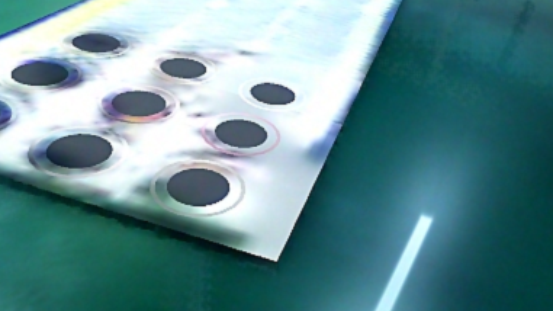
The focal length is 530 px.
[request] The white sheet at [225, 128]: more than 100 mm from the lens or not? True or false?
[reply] true
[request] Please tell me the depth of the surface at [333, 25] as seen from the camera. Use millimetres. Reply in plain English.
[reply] From the viewpoint of this photo, the surface at [333, 25] is 261 mm away.
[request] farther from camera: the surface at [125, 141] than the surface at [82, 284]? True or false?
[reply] true
